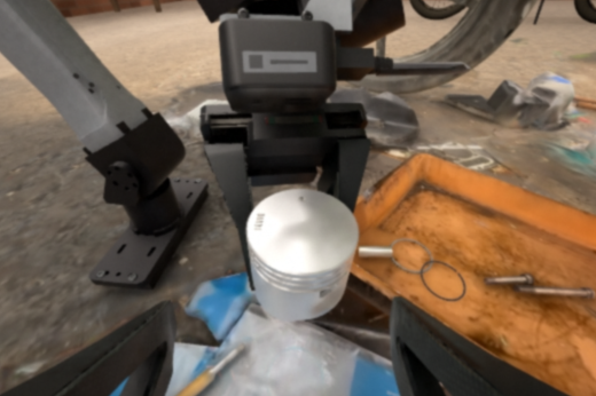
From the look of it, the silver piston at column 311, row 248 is 11.6 cm from the camera.
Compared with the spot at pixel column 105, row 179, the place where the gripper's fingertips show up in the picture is lower.
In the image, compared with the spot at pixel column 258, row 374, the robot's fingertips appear higher.
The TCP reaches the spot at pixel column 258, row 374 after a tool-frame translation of 2.8 cm left, 17.3 cm down and 10.6 cm forward.
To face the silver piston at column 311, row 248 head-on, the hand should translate 1.2 cm right and 0.8 cm up.
